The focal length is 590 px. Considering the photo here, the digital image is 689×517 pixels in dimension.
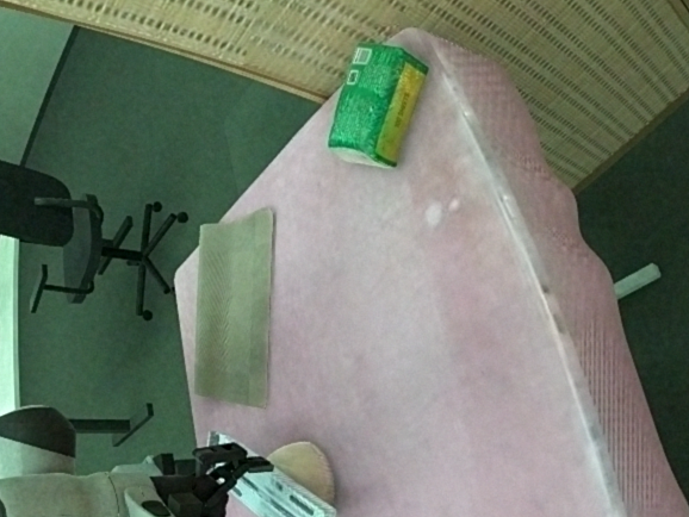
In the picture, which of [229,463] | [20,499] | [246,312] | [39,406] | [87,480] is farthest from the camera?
[246,312]

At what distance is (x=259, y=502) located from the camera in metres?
0.701

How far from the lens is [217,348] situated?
38.33 inches

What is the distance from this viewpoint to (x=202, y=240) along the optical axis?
1037 mm

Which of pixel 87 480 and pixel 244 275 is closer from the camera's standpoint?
pixel 87 480

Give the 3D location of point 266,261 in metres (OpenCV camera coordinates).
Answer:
(-0.119, 0.004, 0.903)

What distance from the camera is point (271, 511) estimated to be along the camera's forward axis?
26.75 inches

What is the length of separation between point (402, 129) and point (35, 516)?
0.582m

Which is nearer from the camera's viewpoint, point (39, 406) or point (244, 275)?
point (39, 406)

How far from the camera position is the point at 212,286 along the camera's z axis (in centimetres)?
100.1

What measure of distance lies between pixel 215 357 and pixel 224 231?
21.7 centimetres

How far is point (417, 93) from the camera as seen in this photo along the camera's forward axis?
69.9cm

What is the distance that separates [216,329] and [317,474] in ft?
1.191

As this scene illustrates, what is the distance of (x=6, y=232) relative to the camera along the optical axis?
215.2cm

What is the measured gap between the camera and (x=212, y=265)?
1009mm

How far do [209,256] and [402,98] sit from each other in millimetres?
486

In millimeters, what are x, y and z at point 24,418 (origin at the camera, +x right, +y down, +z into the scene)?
(-348, 170, 563)
